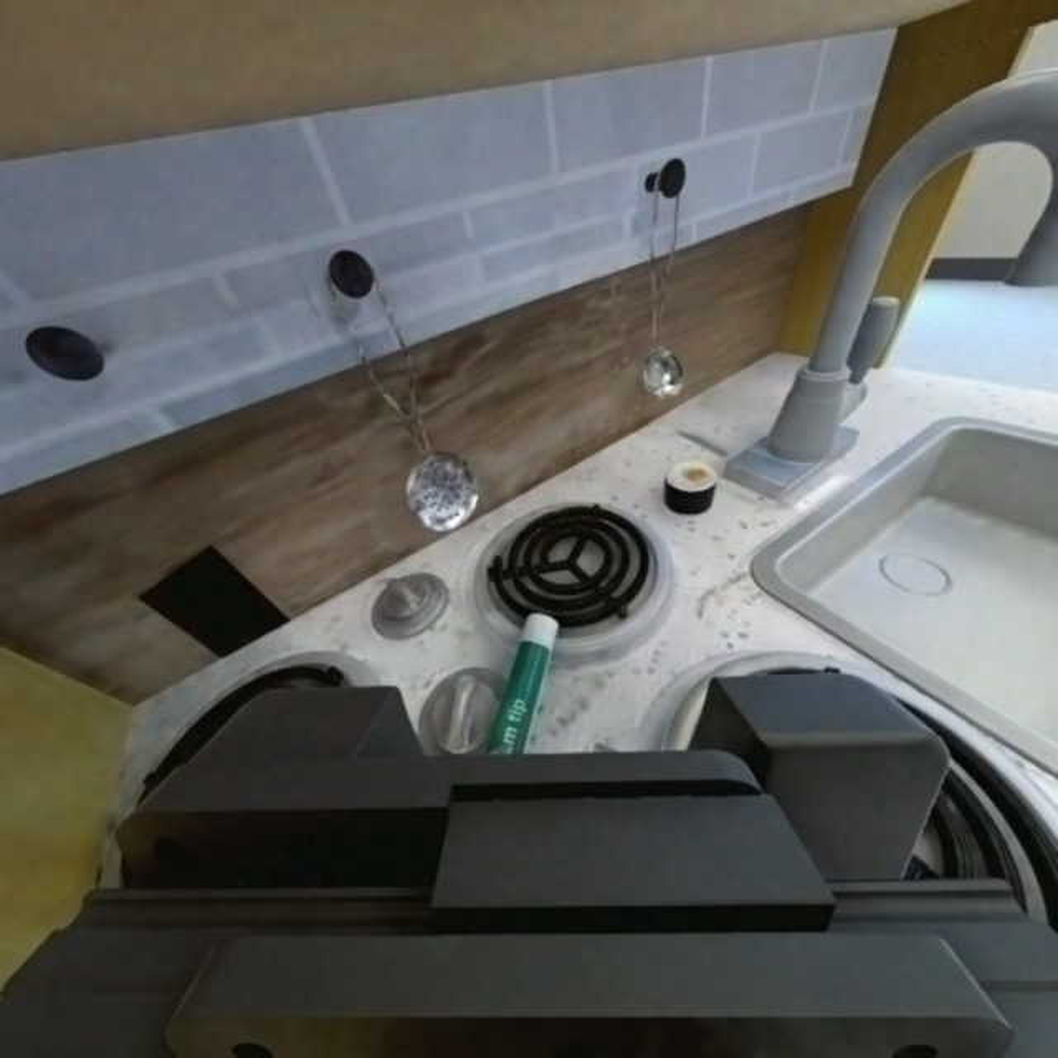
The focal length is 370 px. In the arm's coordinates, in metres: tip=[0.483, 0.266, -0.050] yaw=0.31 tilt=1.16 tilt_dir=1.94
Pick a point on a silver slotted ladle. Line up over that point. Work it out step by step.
Silver slotted ladle: at (435, 457)
Spot straight below the gripper: (564, 782)
Offset right in the picture ≈ -0.058 m
Offset up in the picture ≈ 0.154 m
Picture right, in the arm's axes = (cos(yaw), sin(yaw)) = (cos(0.31), sin(0.31)) = (0.952, 0.305)
Picture up, in the arm's axes = (-sin(yaw), cos(yaw)) = (-0.305, 0.952)
Move = offset right · picture right + offset up · picture up = -0.058 · (0.952, 0.305) + 0.154 · (-0.305, 0.952) = (-0.102, 0.129) m
New position = tip + move = (0.483, 0.266) + (-0.102, 0.129) = (0.381, 0.395) m
Distance to move = √((-0.102)² + 0.129²) = 0.164 m
Already lined up (within 0.02 m)? 0.164 ≥ 0.02, so no
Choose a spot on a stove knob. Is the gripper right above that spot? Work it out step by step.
Stove knob: at (473, 711)
Spot straight below the gripper: (564, 782)
Offset right in the picture ≈ -0.043 m
Offset up in the picture ≈ 0.030 m
Picture right, in the arm's axes = (cos(yaw), sin(yaw)) = (cos(0.31), sin(0.31)) = (0.952, 0.305)
Picture up, in the arm's axes = (-sin(yaw), cos(yaw)) = (-0.305, 0.952)
Move = offset right · picture right + offset up · picture up = -0.043 · (0.952, 0.305) + 0.030 · (-0.305, 0.952) = (-0.050, 0.015) m
New position = tip + move = (0.483, 0.266) + (-0.050, 0.015) = (0.433, 0.281) m
Distance to move = √((-0.050)² + 0.015²) = 0.052 m
Lined up (within 0.02 m)? 0.052 ≥ 0.02, so no
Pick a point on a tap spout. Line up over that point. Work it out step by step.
Tap spout: at (999, 111)
Spot straight below the gripper: (564, 782)
Offset right in the picture ≈ 0.209 m
Offset up in the picture ≈ 0.173 m
Picture right, in the arm's axes = (cos(yaw), sin(yaw)) = (cos(0.31), sin(0.31)) = (0.952, 0.305)
Picture up, in the arm's axes = (-sin(yaw), cos(yaw)) = (-0.305, 0.952)
Move = offset right · picture right + offset up · picture up = 0.209 · (0.952, 0.305) + 0.173 · (-0.305, 0.952) = (0.146, 0.228) m
New position = tip + move = (0.483, 0.266) + (0.146, 0.228) = (0.629, 0.494) m
Distance to move = √(0.146² + 0.228²) = 0.271 m
Already lined up (within 0.02 m)? 0.271 ≥ 0.02, so no
